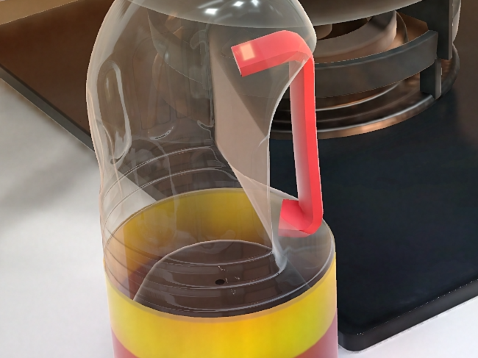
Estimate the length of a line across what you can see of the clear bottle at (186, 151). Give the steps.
Real size ≈ 9.9 cm
Edges: (97, 159), (316, 140)
Size in pixels = √((316 - 97)² + (159 - 140)²) = 220 px
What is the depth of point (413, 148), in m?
1.04
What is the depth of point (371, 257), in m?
0.94
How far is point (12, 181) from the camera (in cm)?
104.2
